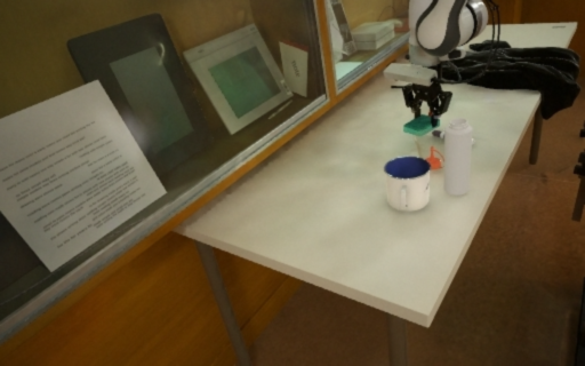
(1) Need to know how long the white bottle is before moving on.
Solution: 0.169 m.
(2) How far into the scene is the black cloth at (563, 69), counting from the camera?
Solution: 1.381 m.
(3) Compute the norm of the vector from the black cloth at (563, 69) to the white bottle at (454, 184).
Solution: 0.809 m.
